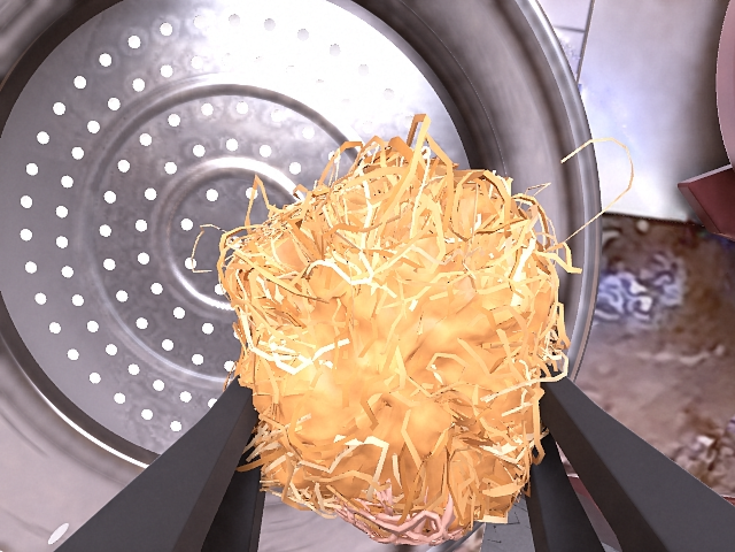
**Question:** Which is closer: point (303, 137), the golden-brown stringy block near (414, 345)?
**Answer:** I'd say the golden-brown stringy block near (414, 345).

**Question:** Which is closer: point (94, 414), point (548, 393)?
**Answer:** I'd say point (548, 393).

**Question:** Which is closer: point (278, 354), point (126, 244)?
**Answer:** I'd say point (278, 354).

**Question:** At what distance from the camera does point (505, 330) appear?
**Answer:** Its depth is about 102 mm.

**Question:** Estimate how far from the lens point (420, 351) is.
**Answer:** The camera is 102 mm from point (420, 351).

